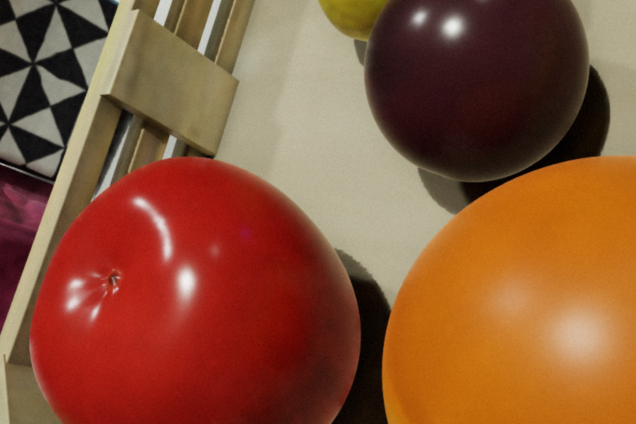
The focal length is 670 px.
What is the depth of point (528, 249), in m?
0.090
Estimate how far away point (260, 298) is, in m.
0.131
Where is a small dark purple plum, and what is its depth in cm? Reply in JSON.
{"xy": [499, 52], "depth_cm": 13.4}
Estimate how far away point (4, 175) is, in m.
0.271
